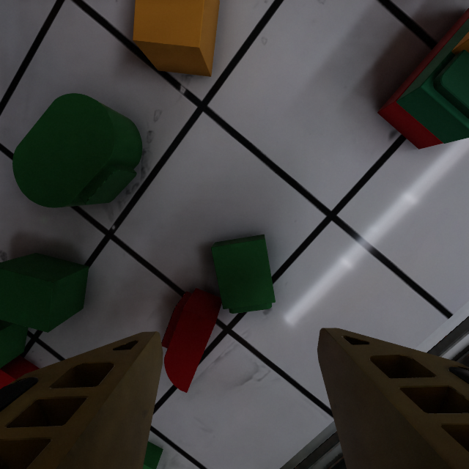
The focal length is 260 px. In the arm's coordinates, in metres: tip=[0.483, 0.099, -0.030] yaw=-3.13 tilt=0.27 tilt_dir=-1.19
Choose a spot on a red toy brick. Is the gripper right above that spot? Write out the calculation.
Red toy brick: pixel (198, 318)
Spot straight below the gripper: (246, 281)
Gap right in the image ≈ -0.026 m
Gap up in the image ≈ -0.016 m
Image right, in the arm's axes = (cos(yaw), sin(yaw)) = (cos(-3.13), sin(-3.13)) = (-1.000, -0.012)
Image up, in the arm's axes = (-sin(yaw), cos(yaw)) = (0.012, -1.000)
Move = gap right * image right + gap up * image up = -0.026 * (-1.000, -0.012) + (-0.016) * (0.012, -1.000) = (0.026, 0.016) m
Target = tip + move = (0.483, 0.099) + (0.026, 0.016) = (0.509, 0.115) m
Length of the move = sqrt(0.026^2 + 0.016^2) = 0.031 m
Lined up (within 0.02 m)? 0.031 >= 0.02, so no
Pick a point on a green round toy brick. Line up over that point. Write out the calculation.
Green round toy brick: pixel (100, 160)
Spot straight below the gripper: (246, 281)
Gap right in the image ≈ -0.073 m
Gap up in the image ≈ 0.068 m
Image right, in the arm's axes = (cos(yaw), sin(yaw)) = (cos(-3.13), sin(-3.13)) = (-1.000, -0.012)
Image up, in the arm's axes = (-sin(yaw), cos(yaw)) = (0.012, -1.000)
Move = gap right * image right + gap up * image up = -0.073 * (-1.000, -0.012) + 0.068 * (0.012, -1.000) = (0.074, -0.067) m
Target = tip + move = (0.483, 0.099) + (0.074, -0.067) = (0.557, 0.032) m
Length of the move = sqrt(0.074^2 + (-0.067)^2) = 0.100 m
Lined up before the move (within 0.02 m)? 0.100 >= 0.02, so no
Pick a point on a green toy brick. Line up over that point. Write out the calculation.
Green toy brick: pixel (31, 297)
Spot straight below the gripper: (246, 281)
Gap right in the image ≈ -0.121 m
Gap up in the image ≈ -0.006 m
Image right, in the arm's axes = (cos(yaw), sin(yaw)) = (cos(-3.13), sin(-3.13)) = (-1.000, -0.012)
Image up, in the arm's axes = (-sin(yaw), cos(yaw)) = (0.012, -1.000)
Move = gap right * image right + gap up * image up = -0.121 * (-1.000, -0.012) + (-0.006) * (0.012, -1.000) = (0.121, 0.007) m
Target = tip + move = (0.483, 0.099) + (0.121, 0.007) = (0.604, 0.106) m
Length of the move = sqrt(0.121^2 + 0.007^2) = 0.121 m
Lined up before the move (within 0.02 m)? 0.121 >= 0.02, so no
